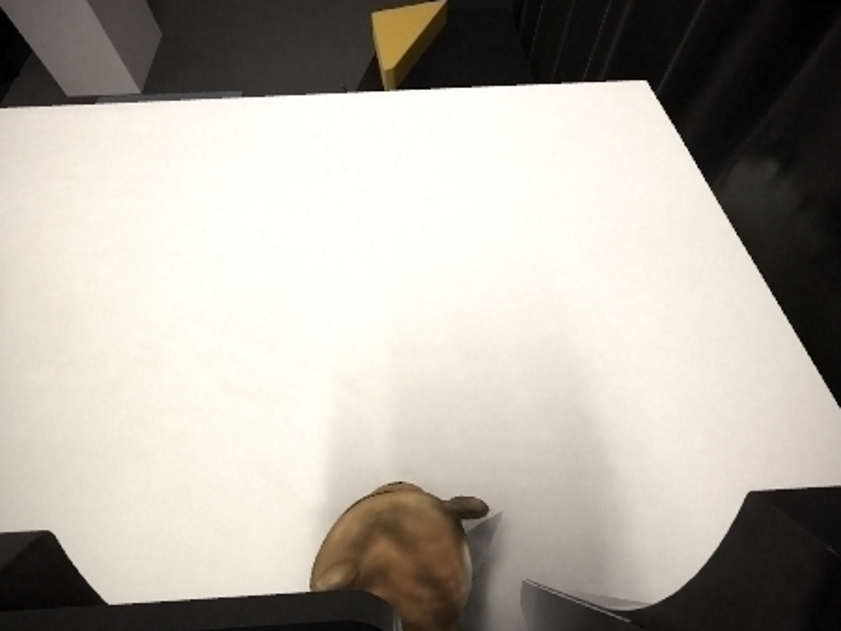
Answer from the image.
To aim directly at the point at [308, 327], the end effector must shift, in its own camera frame, up.
You point straight at the point at [756, 297] after moving 8 inches to the right and 3 inches up.
With respect to the gripper tips, the lateral displacement of the point at [308, 327] is 2 inches to the left.
To line the gripper up with the point at [398, 301], it should move 0 inches to the left and 3 inches up.
The approach-axis offset between the TCP and the point at [756, 297] is 5 inches.
